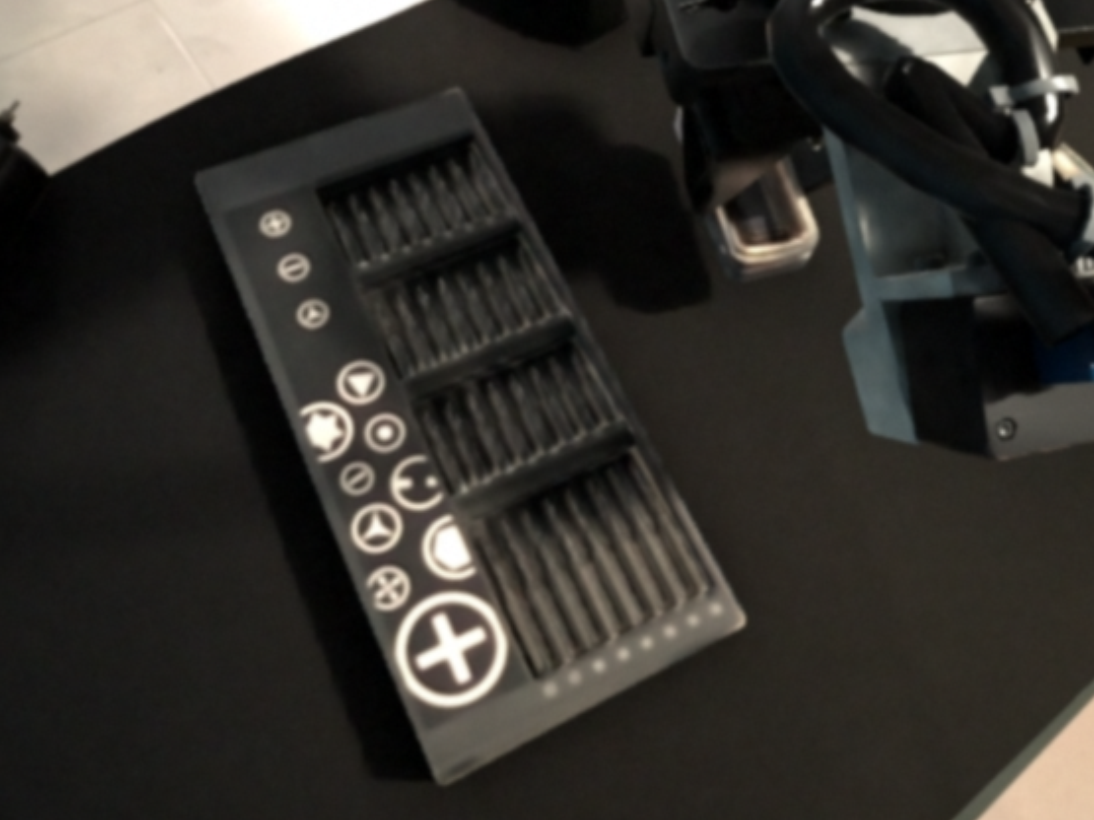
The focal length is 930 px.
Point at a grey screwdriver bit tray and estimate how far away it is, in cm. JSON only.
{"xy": [426, 310], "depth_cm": 28.4}
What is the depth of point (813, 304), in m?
0.32
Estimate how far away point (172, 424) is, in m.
0.28
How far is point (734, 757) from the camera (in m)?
0.26
